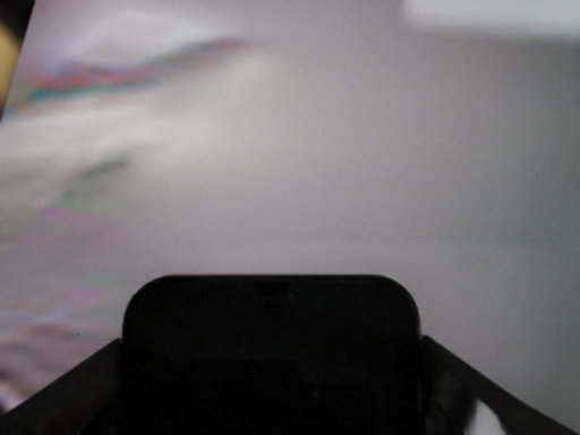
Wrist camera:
the point at <318, 366> camera distance (mm) = 99
distance camera to the point at <417, 402> (mm) = 98
lens-to-point at <252, 395> distance (mm) = 97
